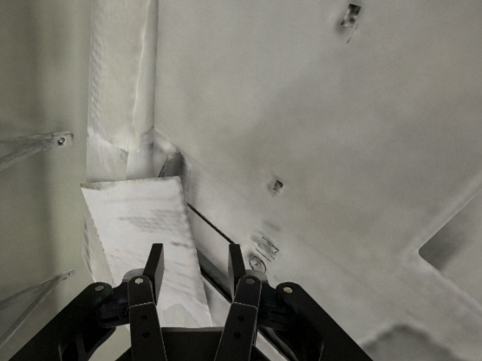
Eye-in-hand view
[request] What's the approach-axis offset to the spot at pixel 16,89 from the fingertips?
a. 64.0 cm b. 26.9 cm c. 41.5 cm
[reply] b.
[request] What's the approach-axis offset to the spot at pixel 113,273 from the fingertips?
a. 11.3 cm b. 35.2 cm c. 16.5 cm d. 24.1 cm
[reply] c.
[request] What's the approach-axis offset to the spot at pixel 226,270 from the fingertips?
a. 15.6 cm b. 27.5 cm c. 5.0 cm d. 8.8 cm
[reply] d.
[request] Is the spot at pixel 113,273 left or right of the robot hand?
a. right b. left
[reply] b.
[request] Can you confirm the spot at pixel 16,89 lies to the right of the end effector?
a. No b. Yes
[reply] a.
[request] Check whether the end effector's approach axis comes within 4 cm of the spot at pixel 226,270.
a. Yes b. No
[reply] b.
